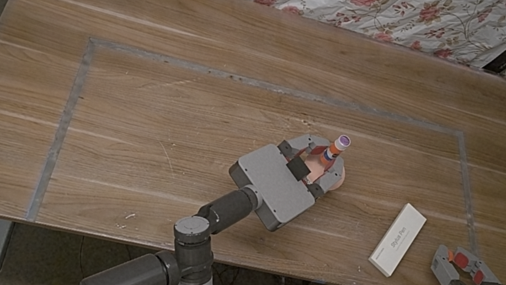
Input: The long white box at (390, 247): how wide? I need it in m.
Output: 0.06
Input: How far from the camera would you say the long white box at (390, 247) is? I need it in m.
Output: 1.24
